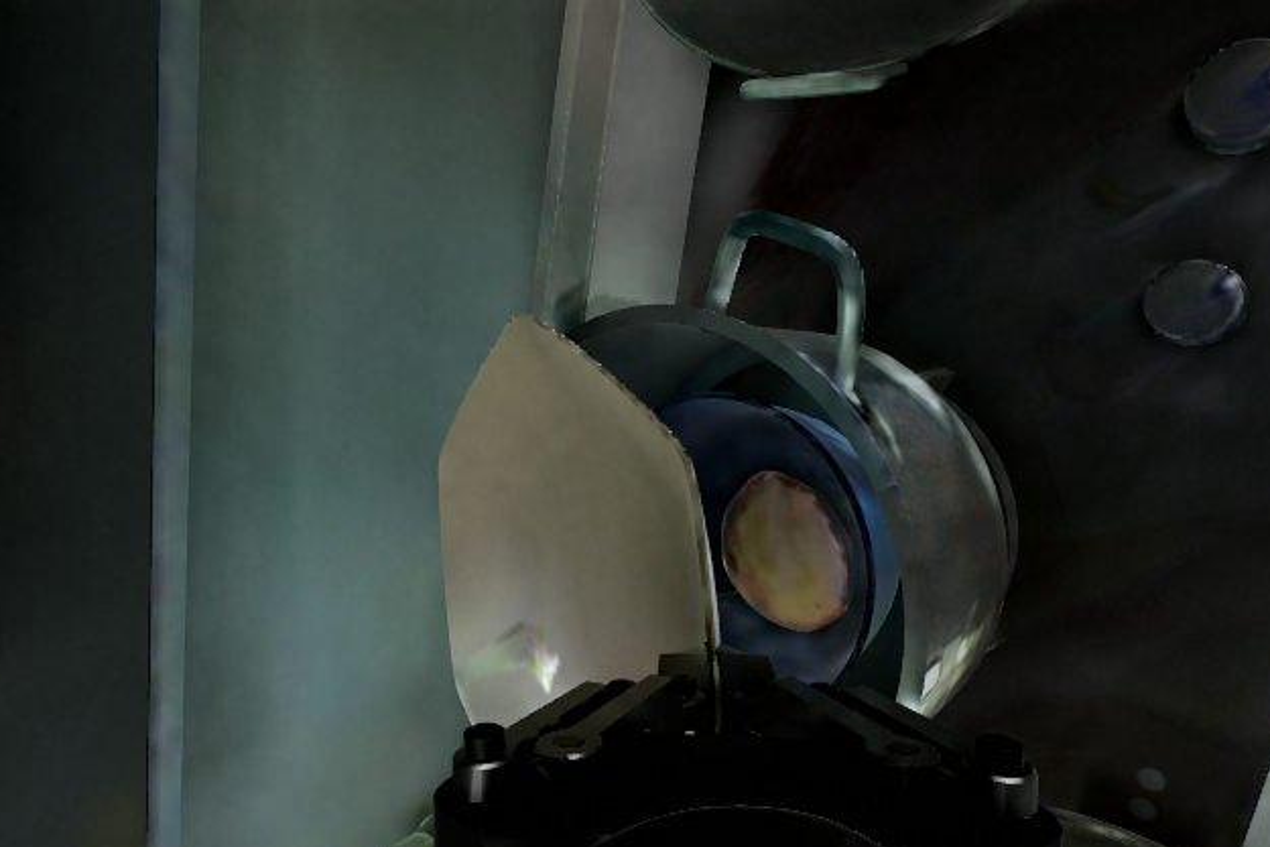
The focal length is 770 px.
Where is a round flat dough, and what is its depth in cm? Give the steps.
Position in the image: (811, 549)
Opposite edges: (733, 497), (845, 609)
Size in pixels = √((845 - 733)² + (609 - 497)²) = 158 px
Actual size ≈ 8.9 cm
Depth = focal length · actual size / size in pixels = 770 · 8.9 / 158 = 43.4 cm
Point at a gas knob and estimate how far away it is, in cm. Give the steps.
Position in the image: (1246, 108)
Opposite edges: (1230, 44), (1258, 149)
Size in pixels = √((1258 - 1230)² + (149 - 44)²) = 109 px
Actual size ≈ 5.2 cm
Depth = focal length · actual size / size in pixels = 770 · 5.2 / 109 = 36.7 cm
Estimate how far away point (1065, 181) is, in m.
0.418
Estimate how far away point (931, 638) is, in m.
0.293
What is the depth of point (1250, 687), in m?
0.380
